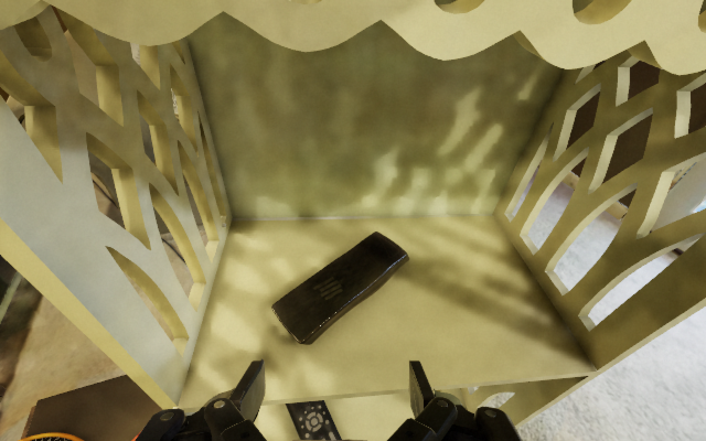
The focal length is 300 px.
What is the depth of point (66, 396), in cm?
58.5
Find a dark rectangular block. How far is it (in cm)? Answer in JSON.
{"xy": [334, 300], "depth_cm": 29.6}
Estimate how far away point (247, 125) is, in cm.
31.9
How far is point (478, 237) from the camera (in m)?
0.409
